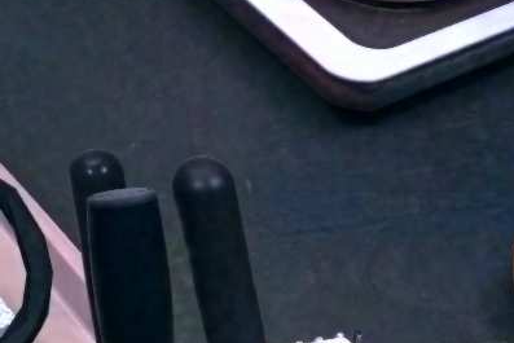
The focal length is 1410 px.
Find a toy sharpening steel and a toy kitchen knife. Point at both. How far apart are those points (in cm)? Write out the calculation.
Toy sharpening steel: at (131, 232), depth ≈ 28.8 cm
Toy kitchen knife: at (228, 286), depth ≈ 30.0 cm
Gap across the image ≈ 2.2 cm
Depth gap = 30.0 − 28.8 = 1.2 cm
Distance = √(gap across the image² + depth gap²) = √(2.2² + 1.2²) = 2.5 cm
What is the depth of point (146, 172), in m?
0.557
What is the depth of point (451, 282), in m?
0.532
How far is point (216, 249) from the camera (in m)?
0.298
